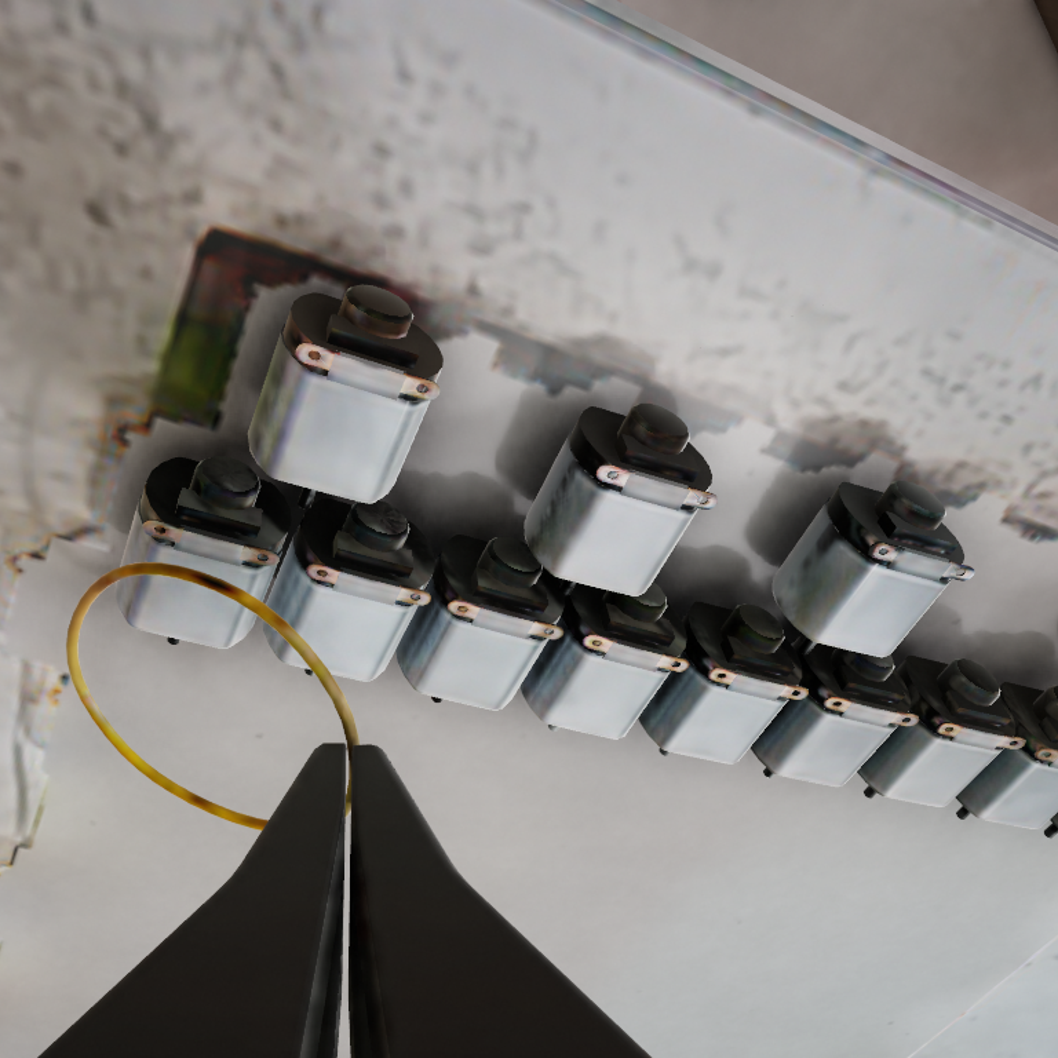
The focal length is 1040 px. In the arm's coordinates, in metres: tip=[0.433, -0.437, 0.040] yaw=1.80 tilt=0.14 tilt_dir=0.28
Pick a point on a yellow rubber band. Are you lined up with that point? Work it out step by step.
Yellow rubber band: pixel (88, 701)
Going straight down, the gripper lands at: (349, 635)
Error right in the picture ~ -0.033 m
Error up in the picture ~ -0.007 m
Picture right, in the arm's axes = (cos(yaw), sin(yaw)) = (cos(1.80), sin(1.80)) = (-0.227, 0.974)
Picture up, in the arm's axes = (-sin(yaw), cos(yaw)) = (-0.974, -0.227)
Move = error right * picture right + error up * picture up = -0.033 * (-0.227, 0.974) + (-0.007) * (-0.974, -0.227) = (0.014, -0.031) m
Goal = tip + move = (0.433, -0.437) + (0.014, -0.031) = (0.447, -0.468) m
Distance to move = sqrt(0.014**2 + (-0.031)**2) = 0.034 m
Lined up (within 0.02 m)? 0.034 >= 0.02, so no
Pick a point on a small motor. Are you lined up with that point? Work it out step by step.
Small motor: pixel (891, 577)
Going straight down, the gripper lands at: (349, 635)
Error right in the picture ~ 0.072 m
Error up in the picture ~ 0.010 m
Picture right, in the arm's axes = (cos(yaw), sin(yaw)) = (cos(1.80), sin(1.80)) = (-0.227, 0.974)
Picture up, in the arm's axes = (-sin(yaw), cos(yaw)) = (-0.974, -0.227)
Move = error right * picture right + error up * picture up = 0.072 * (-0.227, 0.974) + 0.010 * (-0.974, -0.227) = (-0.026, 0.068) m
Goal = tip + move = (0.433, -0.437) + (-0.026, 0.068) = (0.407, -0.369) m
Distance to move = sqrt((-0.026)**2 + 0.068**2) = 0.073 m
Lined up (within 0.02 m)? 0.073 >= 0.02, so no
